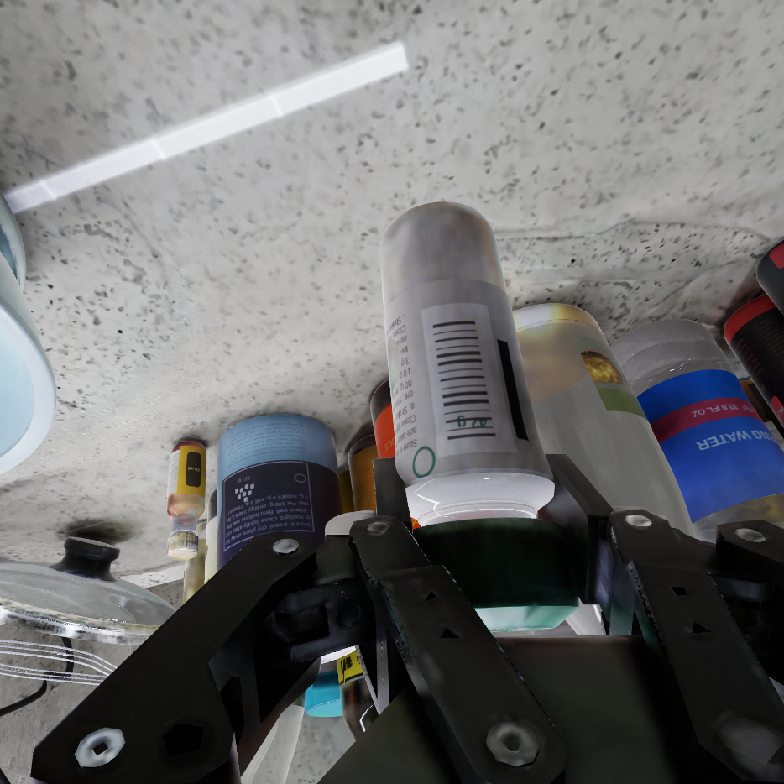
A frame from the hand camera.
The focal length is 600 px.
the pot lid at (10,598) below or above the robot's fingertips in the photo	below
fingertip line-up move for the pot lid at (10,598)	left by 10 inches, down by 7 inches
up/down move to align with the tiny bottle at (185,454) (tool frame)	down by 3 inches
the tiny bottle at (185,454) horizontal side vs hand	left
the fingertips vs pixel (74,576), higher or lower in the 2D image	higher
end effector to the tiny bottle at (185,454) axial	9 inches
